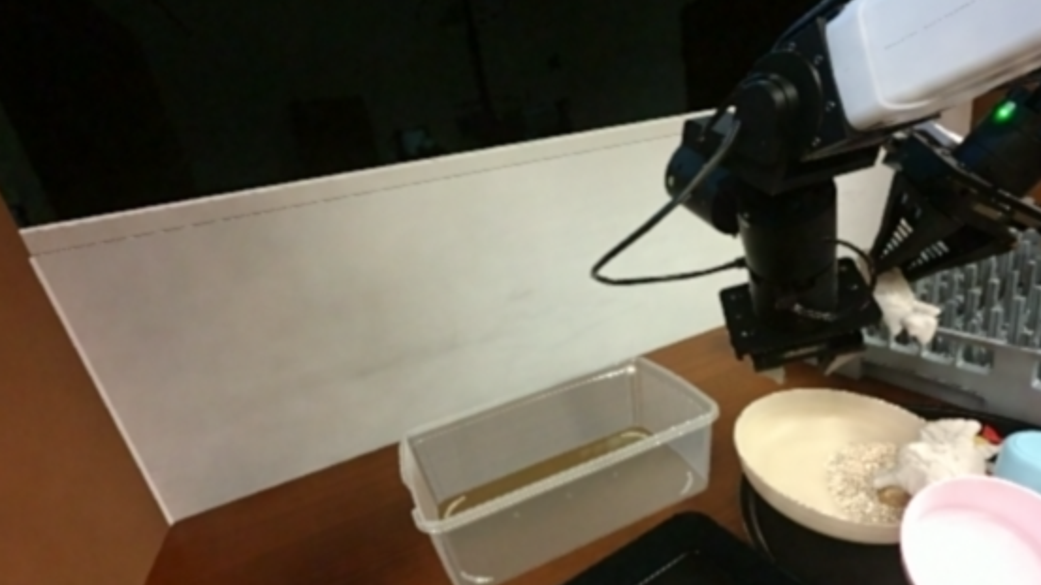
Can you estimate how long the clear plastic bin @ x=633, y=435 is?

Roughly 325 mm.

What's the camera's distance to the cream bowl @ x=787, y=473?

537 mm or so.

